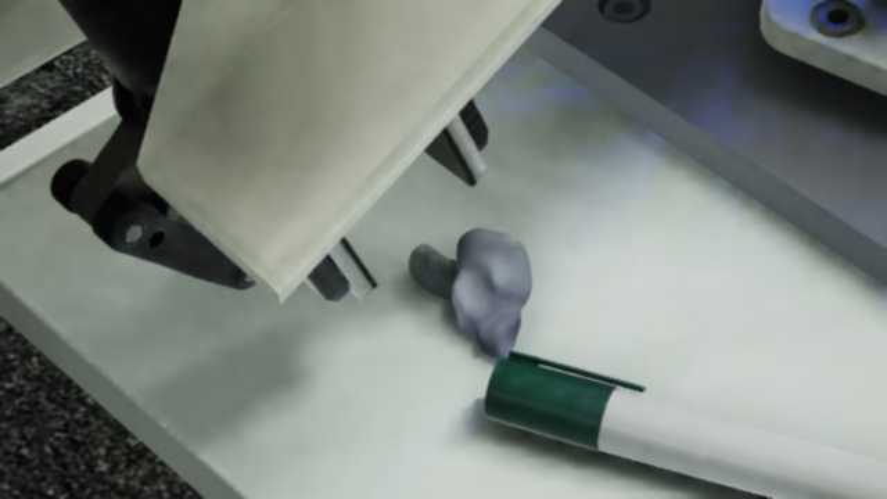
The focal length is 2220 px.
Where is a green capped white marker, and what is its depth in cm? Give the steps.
Position in the image: (722, 440)
Edge pixels: (736, 487), (753, 427)
Size in pixels = sqrt((753 - 736)^2 + (487 - 427)^2) = 62 px
Real size ≈ 1.7 cm
Distance = focal length * real size / size in pixels = 2220 * 1.7 / 62 = 60.9 cm
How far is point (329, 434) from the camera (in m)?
0.628
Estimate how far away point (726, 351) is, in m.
0.637
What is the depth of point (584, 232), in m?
0.673
